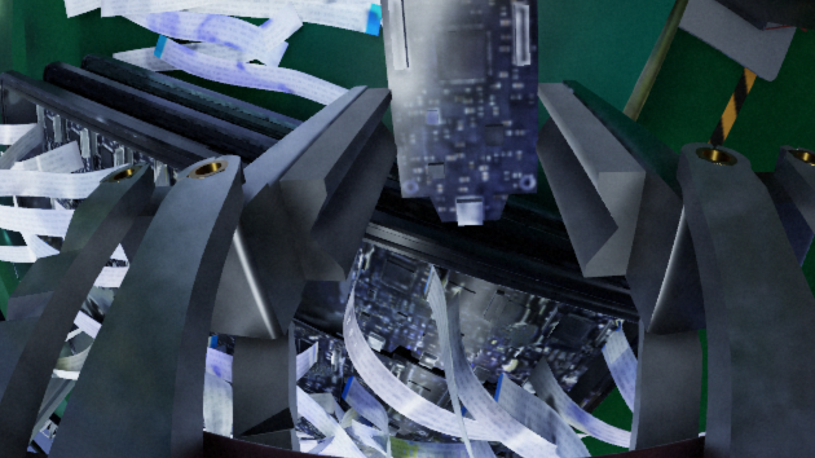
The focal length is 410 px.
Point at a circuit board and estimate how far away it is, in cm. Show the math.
Location: (481, 74)
Endpoints: (390, 106), (538, 99)
Size in pixels = sqrt((538 - 390)^2 + (106 - 99)^2) = 148 px
Physical size: about 4.1 cm
Distance = focal length * physical size / size in pixels = 410 * 4.1 / 148 = 11.4 cm
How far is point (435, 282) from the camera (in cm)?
16.7
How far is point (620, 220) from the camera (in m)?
0.060
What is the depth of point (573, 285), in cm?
15.3
